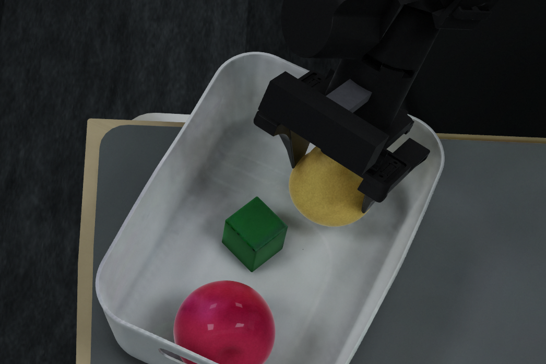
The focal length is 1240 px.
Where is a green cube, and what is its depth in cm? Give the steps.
Position in the image: (242, 229)
Edges: (233, 254), (275, 213)
Size in pixels = √((275 − 233)² + (254 − 213)²) = 59 px
Actual size ≈ 5.3 cm
Distance from the camera = focal length × actual size / size in pixels = 1240 × 5.3 / 59 = 111.4 cm
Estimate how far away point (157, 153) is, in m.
1.123
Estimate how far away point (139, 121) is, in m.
1.138
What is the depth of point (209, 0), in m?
2.181
